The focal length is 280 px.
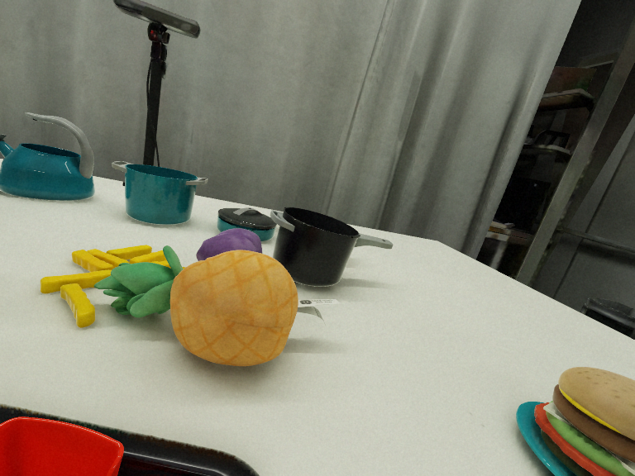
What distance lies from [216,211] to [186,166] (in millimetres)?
336

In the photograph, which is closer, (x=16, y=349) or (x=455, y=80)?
(x=16, y=349)

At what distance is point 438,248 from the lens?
0.882 meters

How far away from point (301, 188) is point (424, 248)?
479mm

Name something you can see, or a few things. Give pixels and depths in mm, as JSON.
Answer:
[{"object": "black saucepan", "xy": [316, 235], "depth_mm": 352}, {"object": "teal pot", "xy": [176, 189], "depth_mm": 466}, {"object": "toy hamburger", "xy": [615, 406], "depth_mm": 176}, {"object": "yellow fry", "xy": [85, 311], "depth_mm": 218}]

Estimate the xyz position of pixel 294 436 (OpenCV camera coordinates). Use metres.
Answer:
(-0.014, 0.124, 0.174)

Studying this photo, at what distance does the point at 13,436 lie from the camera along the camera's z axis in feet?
0.270

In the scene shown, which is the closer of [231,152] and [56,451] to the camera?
[56,451]

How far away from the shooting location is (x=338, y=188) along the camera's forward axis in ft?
3.348

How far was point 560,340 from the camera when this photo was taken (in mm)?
417

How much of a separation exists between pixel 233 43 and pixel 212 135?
0.889 ft

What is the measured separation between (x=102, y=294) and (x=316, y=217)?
0.291 metres

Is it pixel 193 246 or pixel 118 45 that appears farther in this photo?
pixel 118 45

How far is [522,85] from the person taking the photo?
1344 millimetres

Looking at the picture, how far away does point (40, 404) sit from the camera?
0.156m

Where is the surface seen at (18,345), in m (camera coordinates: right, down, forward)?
(-0.201, 0.073, 0.188)

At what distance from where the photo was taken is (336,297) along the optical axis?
375 millimetres

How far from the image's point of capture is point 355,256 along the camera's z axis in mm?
578
